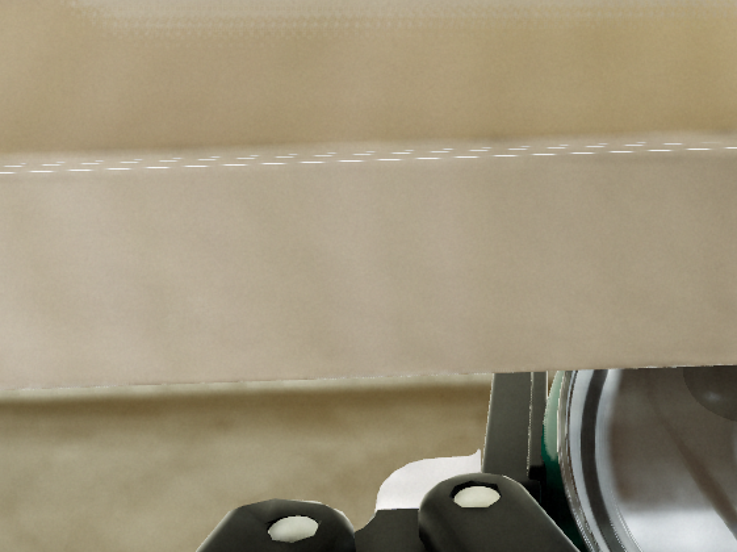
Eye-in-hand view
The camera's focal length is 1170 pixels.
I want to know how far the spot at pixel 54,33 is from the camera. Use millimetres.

87 millimetres

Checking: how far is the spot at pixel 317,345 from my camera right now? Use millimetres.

81 millimetres

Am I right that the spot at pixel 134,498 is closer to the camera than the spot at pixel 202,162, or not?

No

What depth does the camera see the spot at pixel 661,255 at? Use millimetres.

73 millimetres

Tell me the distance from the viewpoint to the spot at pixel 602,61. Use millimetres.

76 millimetres

